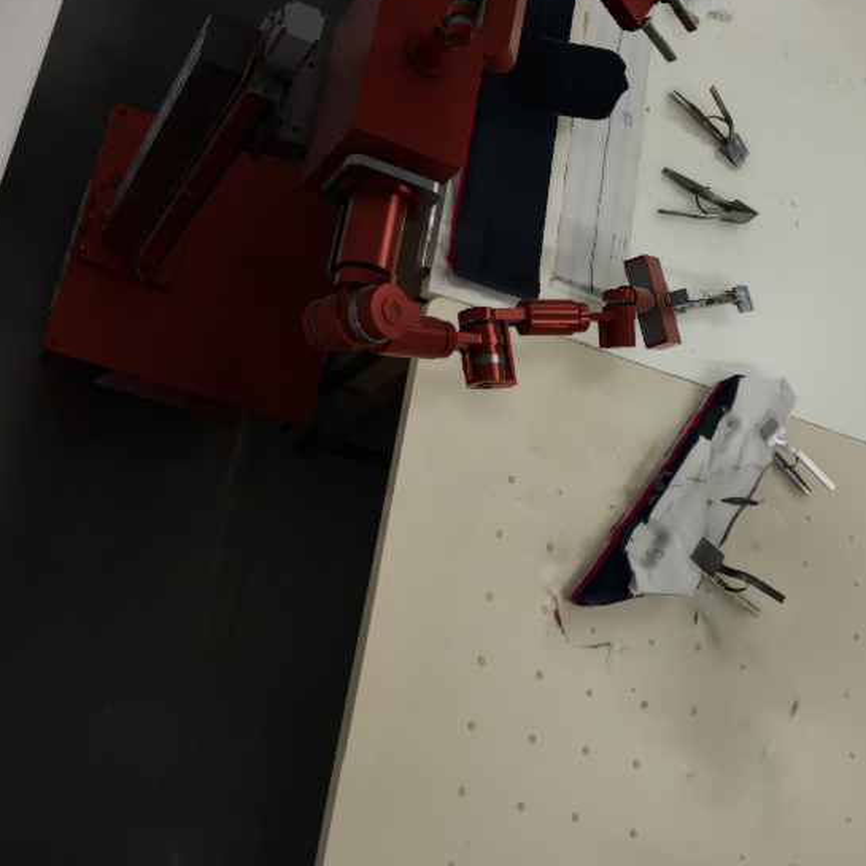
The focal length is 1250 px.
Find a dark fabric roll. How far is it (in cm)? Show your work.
Position in the image: (582, 73)
Edge pixels: (515, 70), (627, 90)
Apparent size = sqrt((627 - 515)**2 + (90 - 70)**2) = 114 px
Physical size ~ 21.0 cm
Distance = focal length * physical size / apparent size = 1250 * 21.0 / 114 = 230.3 cm
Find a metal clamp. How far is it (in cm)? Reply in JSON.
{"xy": [707, 550], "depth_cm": 222.6}
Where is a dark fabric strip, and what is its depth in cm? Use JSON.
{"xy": [498, 153], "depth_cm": 230.4}
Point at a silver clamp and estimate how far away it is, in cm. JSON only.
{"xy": [773, 437], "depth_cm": 234.5}
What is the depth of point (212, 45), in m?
1.824
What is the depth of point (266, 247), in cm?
268.7
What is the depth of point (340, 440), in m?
2.674
